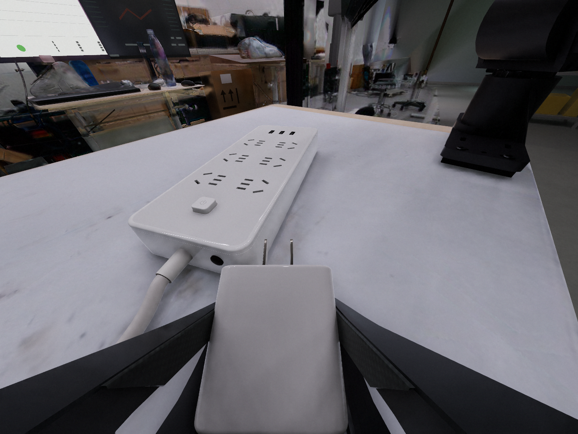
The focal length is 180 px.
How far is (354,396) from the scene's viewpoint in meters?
0.061

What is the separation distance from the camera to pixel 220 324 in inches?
2.46

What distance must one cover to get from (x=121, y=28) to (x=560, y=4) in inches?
71.36

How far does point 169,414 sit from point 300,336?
0.047m

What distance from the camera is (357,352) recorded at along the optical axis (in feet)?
0.159

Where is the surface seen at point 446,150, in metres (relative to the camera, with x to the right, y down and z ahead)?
(0.179, -0.075, 0.205)

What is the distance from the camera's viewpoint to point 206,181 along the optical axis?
0.146 meters

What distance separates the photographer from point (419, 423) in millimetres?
29

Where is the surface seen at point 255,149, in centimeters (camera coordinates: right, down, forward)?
(-3.6, -7.2, 19.2)

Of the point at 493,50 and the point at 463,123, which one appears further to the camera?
the point at 463,123

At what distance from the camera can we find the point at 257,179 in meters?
0.145

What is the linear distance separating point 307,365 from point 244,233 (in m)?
0.066

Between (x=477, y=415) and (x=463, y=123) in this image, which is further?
(x=463, y=123)

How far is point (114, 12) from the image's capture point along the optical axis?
103.8 centimetres

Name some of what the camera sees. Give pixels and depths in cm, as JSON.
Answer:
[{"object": "white wall charger plug", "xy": [287, 335], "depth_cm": 6.0}, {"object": "white power strip", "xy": [193, 231], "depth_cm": 10.4}]

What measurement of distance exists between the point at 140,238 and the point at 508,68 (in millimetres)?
391

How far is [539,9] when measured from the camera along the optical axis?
0.154 m
